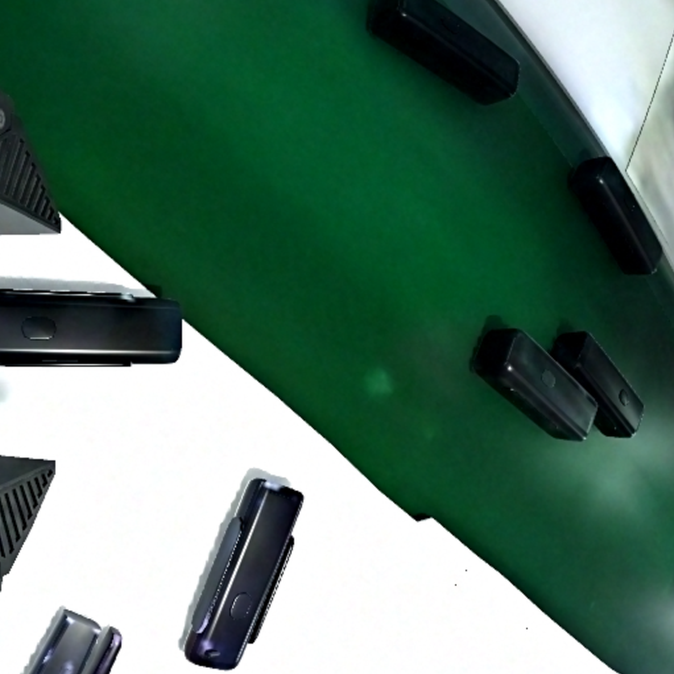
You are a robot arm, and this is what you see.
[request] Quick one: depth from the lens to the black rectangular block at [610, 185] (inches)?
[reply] 15.8
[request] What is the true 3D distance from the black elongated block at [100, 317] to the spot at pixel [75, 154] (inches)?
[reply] 3.1
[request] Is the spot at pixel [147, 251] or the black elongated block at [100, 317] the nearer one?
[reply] black elongated block at [100, 317]
